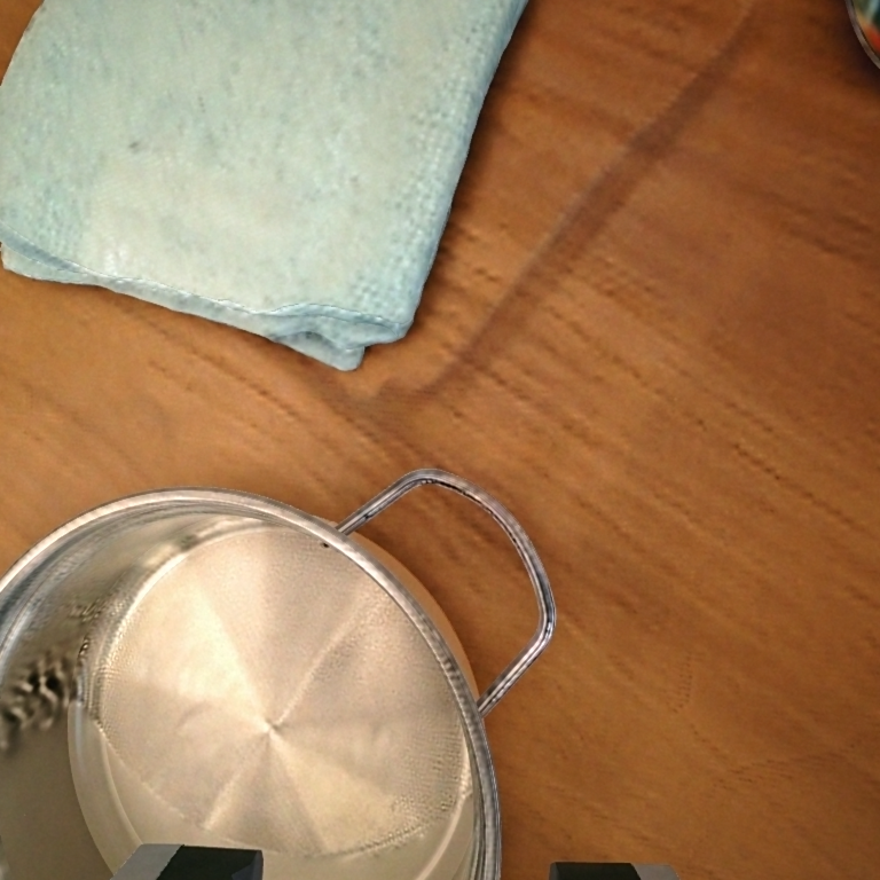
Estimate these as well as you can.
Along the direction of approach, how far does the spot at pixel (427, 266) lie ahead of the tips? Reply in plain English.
I'd say 1.3 in.
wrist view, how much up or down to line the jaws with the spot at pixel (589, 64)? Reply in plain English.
It's 5.5 in up.
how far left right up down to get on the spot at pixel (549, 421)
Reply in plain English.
Approximately 1.0 in to the right and 2.7 in up.
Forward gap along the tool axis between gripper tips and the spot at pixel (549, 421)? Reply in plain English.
Looks like 1.3 in.
